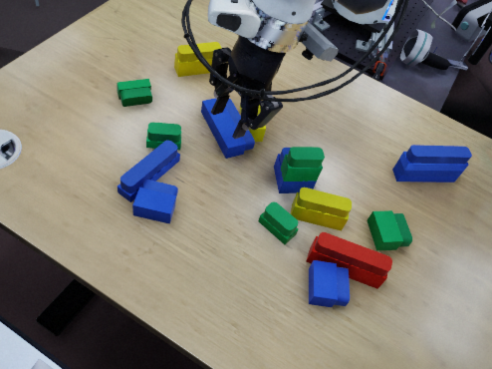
> What would you say the width of the green block @ <296, 168> is, in m? Answer in a sentence.
The width of the green block @ <296, 168> is 0.070 m.
> How far back from the lens is the yellow block @ <336, 206>, in m? Answer in a sentence.
From the viewpoint of this photo, the yellow block @ <336, 206> is 0.839 m away.
> The yellow block @ <336, 206> — how long is it, in m? Answer in a sentence.
At its longest, the yellow block @ <336, 206> measures roughly 0.097 m.
> I'm trying to tell which is farther from the camera, the red block @ <362, 259> or the blue block @ <409, 174>. Answer in a sentence.
When the red block @ <362, 259> and the blue block @ <409, 174> are compared by camera distance, the farther is the blue block.
